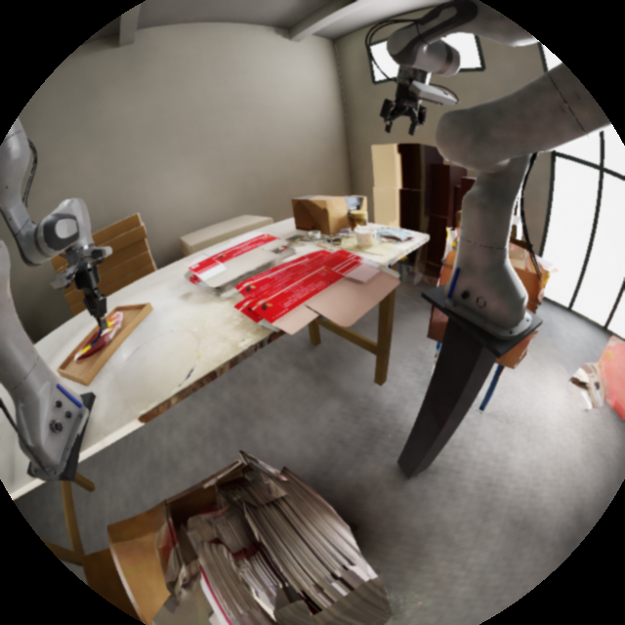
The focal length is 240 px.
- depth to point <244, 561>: 9 inches.
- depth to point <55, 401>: 9 inches.
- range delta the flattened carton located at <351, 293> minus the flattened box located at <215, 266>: -7 inches.
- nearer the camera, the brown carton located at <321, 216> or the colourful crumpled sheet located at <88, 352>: The colourful crumpled sheet.
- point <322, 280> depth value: 23 inches.
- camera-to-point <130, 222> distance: 53 inches.
